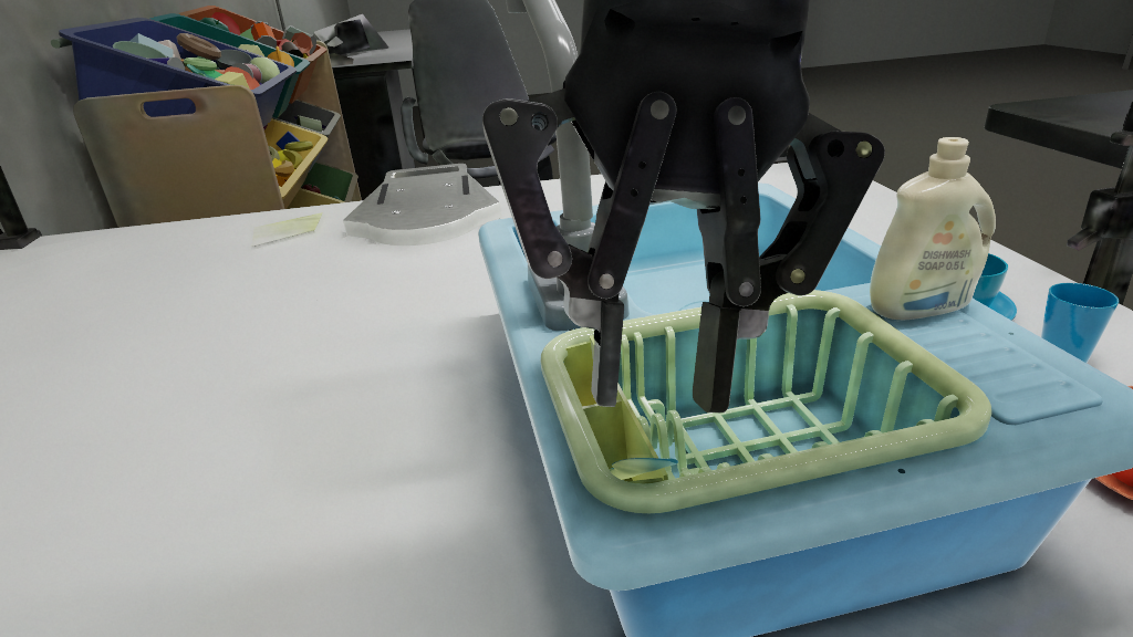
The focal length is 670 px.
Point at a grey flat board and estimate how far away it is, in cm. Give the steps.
Position in the image: (429, 211)
Opposite edges: (349, 214), (494, 197)
Size in the image = sqrt((494 - 349)**2 + (214 - 197)**2) = 146 px
Actual size ~ 18.6 cm
Depth = focal length * actual size / size in the image = 670 * 18.6 / 146 = 85.4 cm
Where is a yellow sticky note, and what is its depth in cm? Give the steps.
Position in the image: (297, 228)
Opposite edges: (252, 237), (319, 220)
Size in the image = sqrt((319 - 252)**2 + (237 - 220)**2) = 69 px
Actual size ~ 8.6 cm
Depth = focal length * actual size / size in the image = 670 * 8.6 / 69 = 83.5 cm
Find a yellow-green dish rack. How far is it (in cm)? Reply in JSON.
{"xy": [585, 426], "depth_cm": 29.7}
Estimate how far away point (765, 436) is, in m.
0.383
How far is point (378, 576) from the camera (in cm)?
36.5
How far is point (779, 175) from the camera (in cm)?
94.9
